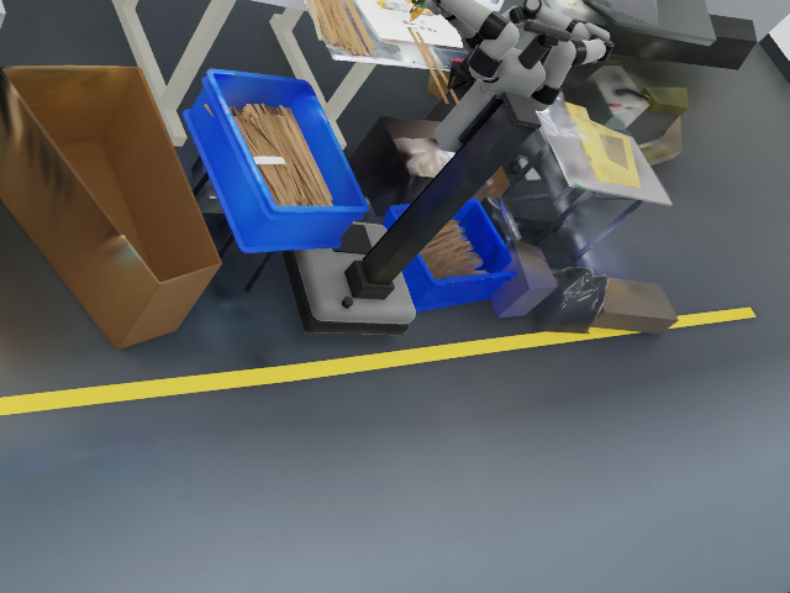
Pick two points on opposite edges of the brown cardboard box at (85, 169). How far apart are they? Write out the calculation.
True span ≈ 97.6 cm
Edge pixels: (43, 65), (155, 337)
Span in pixels = sqrt((155 - 43)^2 + (337 - 65)^2) = 294 px
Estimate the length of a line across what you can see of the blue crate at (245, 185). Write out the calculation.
True span ≈ 65.3 cm
Edge pixels: (237, 71), (312, 249)
Span in pixels = sqrt((312 - 237)^2 + (249 - 71)^2) = 193 px
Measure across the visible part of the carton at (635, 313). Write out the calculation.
True span ≈ 26.5 cm
Edge pixels: (633, 331), (640, 281)
Span in pixels = sqrt((640 - 633)^2 + (331 - 281)^2) = 50 px
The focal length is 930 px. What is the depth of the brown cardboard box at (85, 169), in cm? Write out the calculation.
Distance from the camera = focal length * true span / span in pixels = 930 * 97.6 / 294 = 308.7 cm
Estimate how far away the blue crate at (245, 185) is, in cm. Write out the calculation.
Distance from the camera = focal length * true span / span in pixels = 930 * 65.3 / 193 = 314.7 cm
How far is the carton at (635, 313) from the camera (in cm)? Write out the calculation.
Distance from the camera = focal length * true span / span in pixels = 930 * 26.5 / 50 = 492.9 cm
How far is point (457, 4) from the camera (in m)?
2.866
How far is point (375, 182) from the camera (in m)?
4.241
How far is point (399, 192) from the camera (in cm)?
414.6
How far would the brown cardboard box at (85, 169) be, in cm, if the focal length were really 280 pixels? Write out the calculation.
Distance from the camera = focal length * true span / span in pixels = 280 * 97.6 / 294 = 93.0 cm
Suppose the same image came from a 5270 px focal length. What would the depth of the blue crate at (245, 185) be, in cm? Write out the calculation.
Distance from the camera = focal length * true span / span in pixels = 5270 * 65.3 / 193 = 1783.1 cm
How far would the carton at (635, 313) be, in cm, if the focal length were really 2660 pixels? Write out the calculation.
Distance from the camera = focal length * true span / span in pixels = 2660 * 26.5 / 50 = 1409.8 cm
